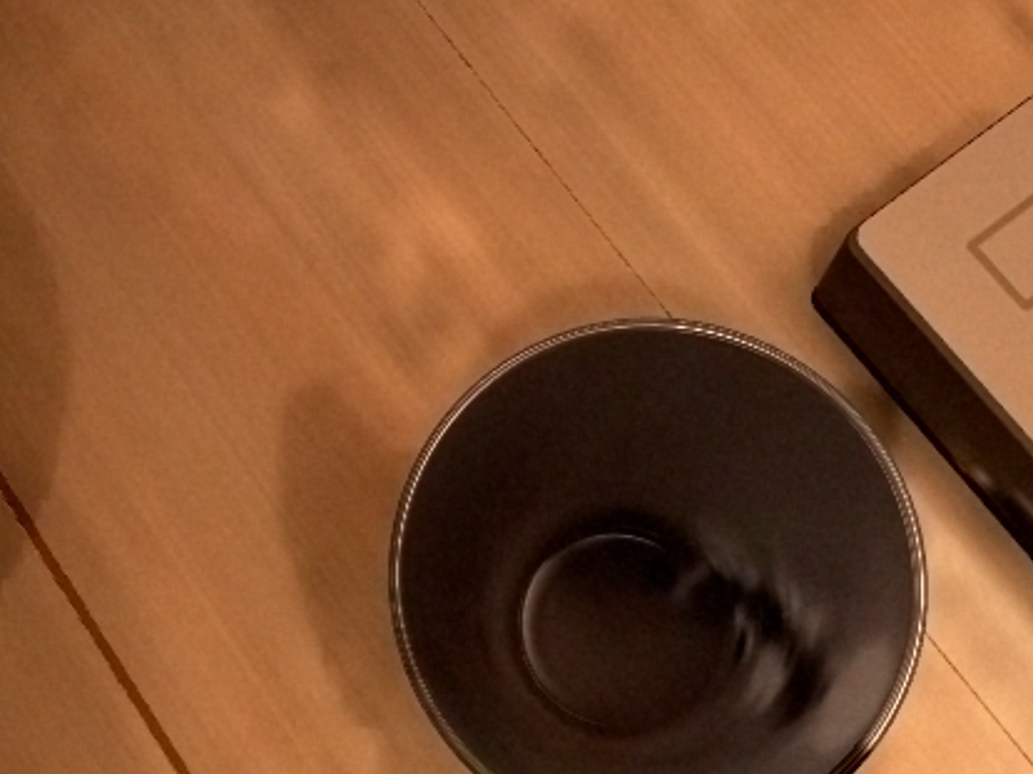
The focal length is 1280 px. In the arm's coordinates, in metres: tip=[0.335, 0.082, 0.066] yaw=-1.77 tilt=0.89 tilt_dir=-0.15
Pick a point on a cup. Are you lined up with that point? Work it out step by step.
Cup: at (568, 533)
Going straight down, the gripper lands at: (572, 749)
Error right in the image ≈ 0.001 m
Error up in the image ≈ 0.046 m
Image right, in the arm's axes = (cos(yaw), sin(yaw)) = (cos(-1.77), sin(-1.77)) = (-0.198, -0.980)
Image up, in the arm's axes = (-sin(yaw), cos(yaw)) = (0.980, -0.198)
Move = error right * image right + error up * image up = 0.001 * (-0.198, -0.980) + 0.046 * (0.980, -0.198) = (0.045, -0.010) m
New position = tip + move = (0.335, 0.082) + (0.045, -0.010) = (0.380, 0.072) m
Length of the move = sqrt(0.045^2 + (-0.010)^2) = 0.046 m
Lined up (within 0.02 m)? 0.046 >= 0.02, so no
